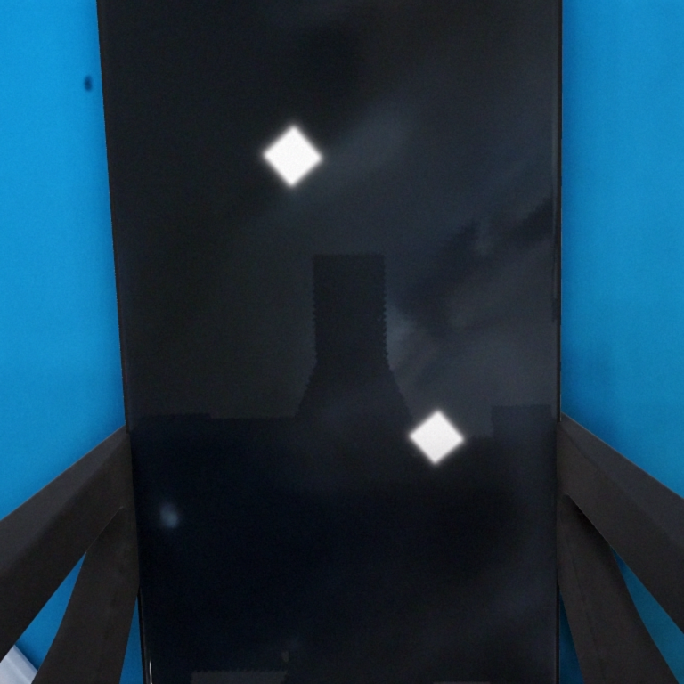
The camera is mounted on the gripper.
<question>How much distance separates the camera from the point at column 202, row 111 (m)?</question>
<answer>0.099</answer>
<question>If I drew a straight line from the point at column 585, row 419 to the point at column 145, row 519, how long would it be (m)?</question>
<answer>0.084</answer>
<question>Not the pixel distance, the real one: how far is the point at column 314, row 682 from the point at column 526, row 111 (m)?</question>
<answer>0.105</answer>
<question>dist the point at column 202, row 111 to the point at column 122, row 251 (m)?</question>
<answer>0.027</answer>
